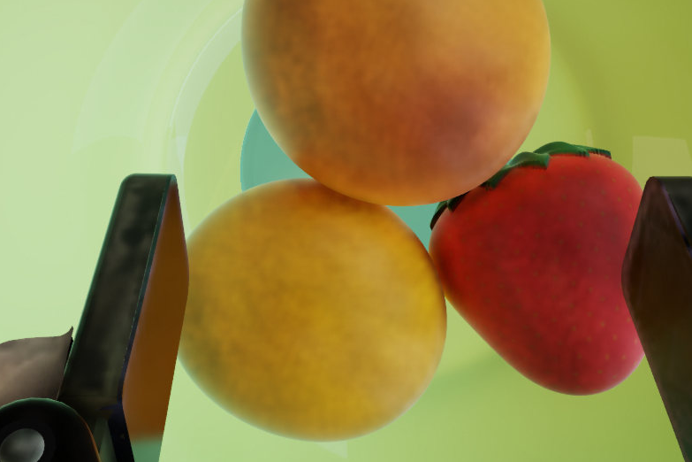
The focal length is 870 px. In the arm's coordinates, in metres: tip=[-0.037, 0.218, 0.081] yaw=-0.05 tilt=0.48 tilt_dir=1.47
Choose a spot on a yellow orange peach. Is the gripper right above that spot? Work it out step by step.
Yellow orange peach: at (406, 84)
Going straight down, the gripper lands at: (393, 176)
Gap right in the picture ≈ 0.001 m
Gap up in the picture ≈ 0.017 m
Picture right, in the arm's axes = (cos(yaw), sin(yaw)) = (cos(-0.05), sin(-0.05)) = (0.999, -0.050)
Picture up, in the arm's axes = (-sin(yaw), cos(yaw)) = (0.050, 0.999)
Move = gap right × picture right + gap up × picture up = 0.001 × (0.999, -0.050) + 0.017 × (0.050, 0.999) = (0.002, 0.017) m
New position = tip + move = (-0.037, 0.218) + (0.002, 0.017) = (-0.035, 0.235) m
Length of the move = √(0.002² + 0.017²) = 0.017 m
Lined up (within 0.02 m)? 0.017 < 0.02, so yes
